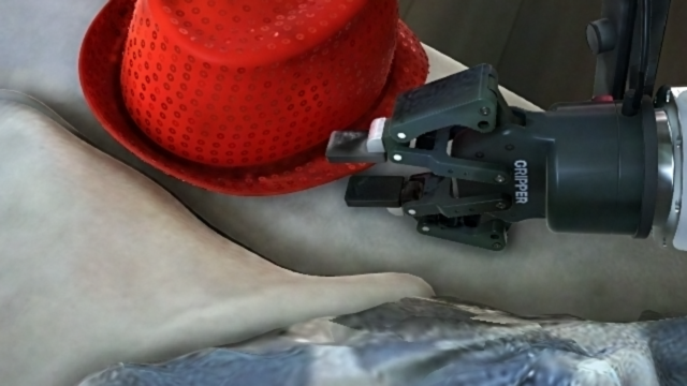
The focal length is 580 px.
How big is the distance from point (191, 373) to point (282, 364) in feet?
0.12

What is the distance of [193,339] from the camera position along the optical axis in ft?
0.84

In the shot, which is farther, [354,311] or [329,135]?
[329,135]

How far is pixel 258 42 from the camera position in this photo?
0.31 meters

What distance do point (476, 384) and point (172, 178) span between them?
0.24 meters

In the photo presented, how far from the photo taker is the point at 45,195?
0.30 meters

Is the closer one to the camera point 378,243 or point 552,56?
point 378,243

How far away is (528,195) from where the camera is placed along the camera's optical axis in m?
0.34

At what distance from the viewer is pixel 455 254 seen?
1.280 feet

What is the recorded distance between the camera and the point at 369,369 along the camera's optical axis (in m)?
0.24

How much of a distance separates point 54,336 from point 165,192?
11.5cm

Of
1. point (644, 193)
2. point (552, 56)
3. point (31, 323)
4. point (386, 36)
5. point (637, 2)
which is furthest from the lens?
point (552, 56)

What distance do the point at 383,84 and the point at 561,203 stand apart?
16.2cm

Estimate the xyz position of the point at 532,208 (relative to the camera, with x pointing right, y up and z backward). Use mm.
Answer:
(112, -9, -345)

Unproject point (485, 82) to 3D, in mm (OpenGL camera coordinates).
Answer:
(71, 55, -289)

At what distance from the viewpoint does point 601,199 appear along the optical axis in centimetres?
29.2

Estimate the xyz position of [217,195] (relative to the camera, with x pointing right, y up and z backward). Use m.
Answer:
(-0.084, -0.002, -0.386)

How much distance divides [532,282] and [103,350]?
27.2cm

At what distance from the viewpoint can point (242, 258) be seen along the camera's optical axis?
310 mm

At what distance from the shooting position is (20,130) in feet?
1.09

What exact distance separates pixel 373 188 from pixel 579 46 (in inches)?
35.45

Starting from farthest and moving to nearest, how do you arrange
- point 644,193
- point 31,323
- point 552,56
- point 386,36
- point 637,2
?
point 552,56
point 386,36
point 637,2
point 644,193
point 31,323

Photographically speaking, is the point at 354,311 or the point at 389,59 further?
the point at 389,59
